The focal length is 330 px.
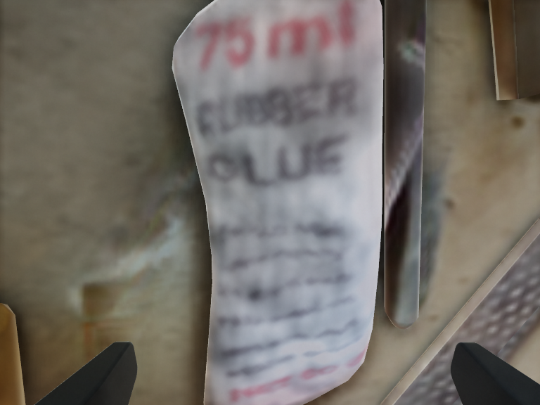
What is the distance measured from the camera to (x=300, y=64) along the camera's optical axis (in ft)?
0.23

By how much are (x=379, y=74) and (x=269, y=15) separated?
0.03 meters

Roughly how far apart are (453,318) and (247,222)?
0.340 feet

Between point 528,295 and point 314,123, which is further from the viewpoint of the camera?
point 528,295

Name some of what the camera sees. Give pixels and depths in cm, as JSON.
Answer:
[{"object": "dark metal bar", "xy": [405, 290], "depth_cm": 10.9}]

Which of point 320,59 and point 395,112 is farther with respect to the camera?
point 395,112

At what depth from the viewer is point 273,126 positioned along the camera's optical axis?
0.07 meters

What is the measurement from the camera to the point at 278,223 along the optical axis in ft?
0.27

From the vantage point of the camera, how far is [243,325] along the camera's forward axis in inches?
3.54

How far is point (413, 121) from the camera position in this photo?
0.09 metres

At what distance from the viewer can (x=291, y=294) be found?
89 mm

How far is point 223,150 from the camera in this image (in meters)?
0.08

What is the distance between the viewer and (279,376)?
0.326 ft

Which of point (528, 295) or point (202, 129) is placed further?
point (528, 295)

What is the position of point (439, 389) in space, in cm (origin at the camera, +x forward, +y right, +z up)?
(13.6, 7.1, -7.8)

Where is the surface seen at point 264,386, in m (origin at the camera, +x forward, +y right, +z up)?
(0.100, -0.002, -0.056)

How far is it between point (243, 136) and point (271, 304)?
45 millimetres

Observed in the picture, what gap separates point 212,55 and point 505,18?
9.1cm
